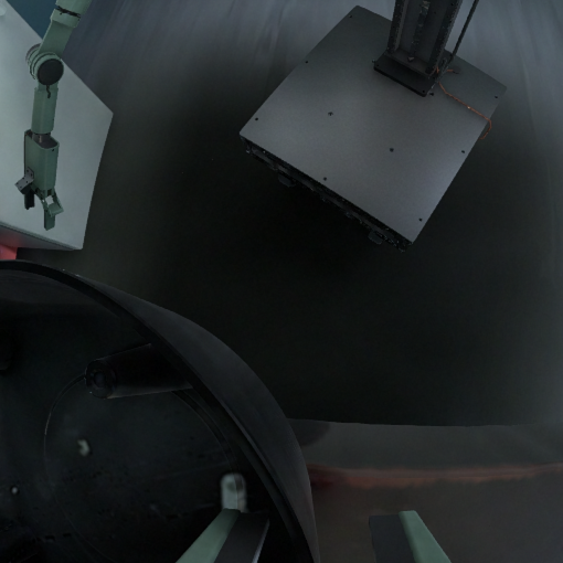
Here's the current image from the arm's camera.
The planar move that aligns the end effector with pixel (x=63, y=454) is 10.4 cm to the left and 0.4 cm up.
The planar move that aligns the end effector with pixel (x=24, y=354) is 12.5 cm to the left and 4.3 cm up.
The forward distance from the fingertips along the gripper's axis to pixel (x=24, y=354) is 3.8 cm.
